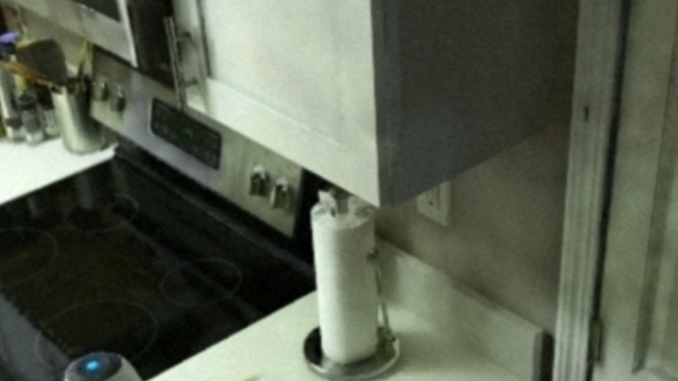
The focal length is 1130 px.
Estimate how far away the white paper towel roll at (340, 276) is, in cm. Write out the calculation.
Physical span ≈ 10.1 cm
Edge pixels: (316, 277), (376, 275)
Span in the image = √((376 − 316)² + (277 − 275)²) = 60 px
Distance = focal length × physical span ÷ span in the image = 1130 × 10.1 ÷ 60 = 190.2 cm
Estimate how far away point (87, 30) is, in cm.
180.1
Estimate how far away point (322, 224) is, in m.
1.824
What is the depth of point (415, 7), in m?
1.386
